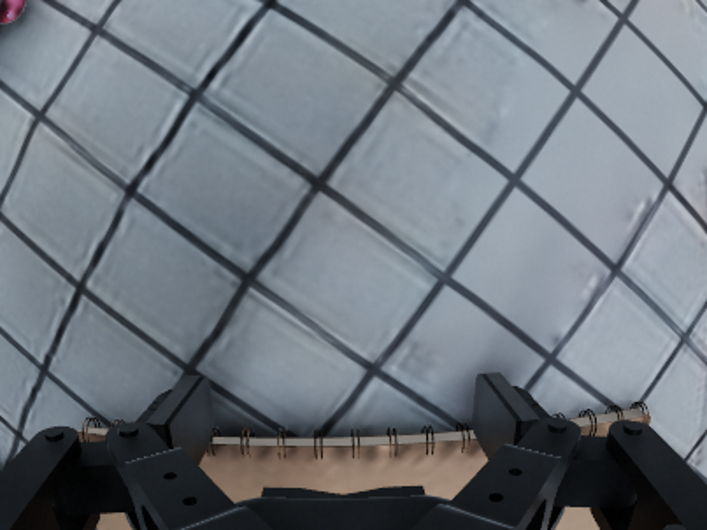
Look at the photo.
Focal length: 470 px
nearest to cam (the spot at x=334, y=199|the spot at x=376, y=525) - The spot at x=376, y=525.
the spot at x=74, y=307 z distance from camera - 141 mm.
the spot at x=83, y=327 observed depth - 142 mm.
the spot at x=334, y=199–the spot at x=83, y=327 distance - 97 mm.
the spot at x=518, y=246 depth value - 141 mm.
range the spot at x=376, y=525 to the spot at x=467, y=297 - 86 mm.
